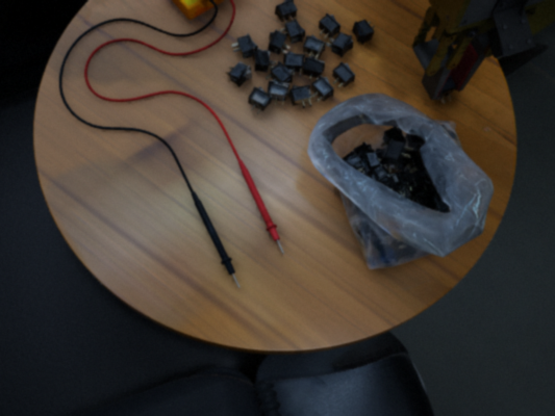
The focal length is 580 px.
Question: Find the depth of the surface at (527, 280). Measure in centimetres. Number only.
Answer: 112.1

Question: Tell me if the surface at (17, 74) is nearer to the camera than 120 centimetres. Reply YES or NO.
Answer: YES

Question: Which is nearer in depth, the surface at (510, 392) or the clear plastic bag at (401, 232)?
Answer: clear plastic bag at (401, 232)

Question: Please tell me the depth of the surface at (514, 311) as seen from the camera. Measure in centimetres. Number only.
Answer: 109.7

